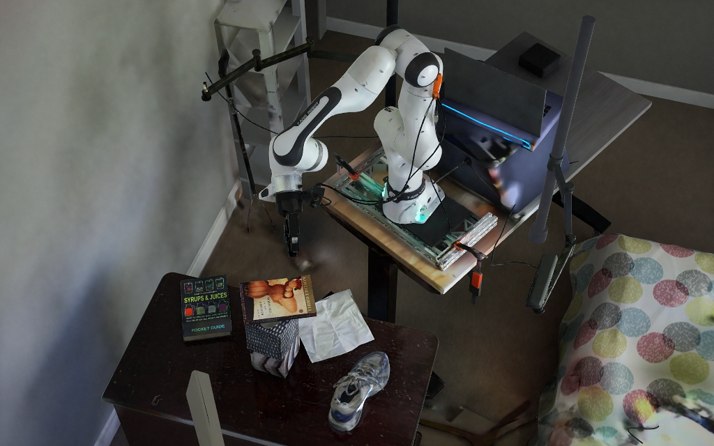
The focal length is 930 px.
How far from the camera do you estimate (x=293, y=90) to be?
13.681 feet

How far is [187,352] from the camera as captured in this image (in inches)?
111.82

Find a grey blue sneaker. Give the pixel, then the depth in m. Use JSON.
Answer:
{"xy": [372, 371], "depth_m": 2.731}

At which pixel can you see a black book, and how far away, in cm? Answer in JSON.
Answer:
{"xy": [209, 301], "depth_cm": 292.7}

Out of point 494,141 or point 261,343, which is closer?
point 261,343

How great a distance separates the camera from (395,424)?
269.4 cm

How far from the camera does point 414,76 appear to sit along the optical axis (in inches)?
100.08

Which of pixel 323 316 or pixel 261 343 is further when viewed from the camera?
pixel 323 316

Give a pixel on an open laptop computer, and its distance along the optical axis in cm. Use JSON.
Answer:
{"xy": [529, 122], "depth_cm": 302.9}

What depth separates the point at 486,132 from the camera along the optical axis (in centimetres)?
311.1

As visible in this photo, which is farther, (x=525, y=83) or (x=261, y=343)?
(x=525, y=83)

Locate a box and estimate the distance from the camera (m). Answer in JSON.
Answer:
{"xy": [281, 333], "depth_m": 2.581}

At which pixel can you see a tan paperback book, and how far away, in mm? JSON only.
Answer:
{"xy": [270, 295], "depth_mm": 2629}

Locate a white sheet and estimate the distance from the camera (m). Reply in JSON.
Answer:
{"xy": [320, 343], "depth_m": 2.862}

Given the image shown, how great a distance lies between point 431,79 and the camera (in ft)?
8.426

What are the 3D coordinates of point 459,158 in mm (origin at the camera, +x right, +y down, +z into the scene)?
(343, -217, 3126)

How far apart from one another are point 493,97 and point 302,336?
993 millimetres

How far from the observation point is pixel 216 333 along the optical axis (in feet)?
9.381

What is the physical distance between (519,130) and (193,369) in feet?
4.284

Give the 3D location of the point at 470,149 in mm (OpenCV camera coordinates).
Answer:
(372, -242, 3057)

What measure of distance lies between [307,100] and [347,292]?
4.730ft

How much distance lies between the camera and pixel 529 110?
117.40 inches

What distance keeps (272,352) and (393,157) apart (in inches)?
28.55
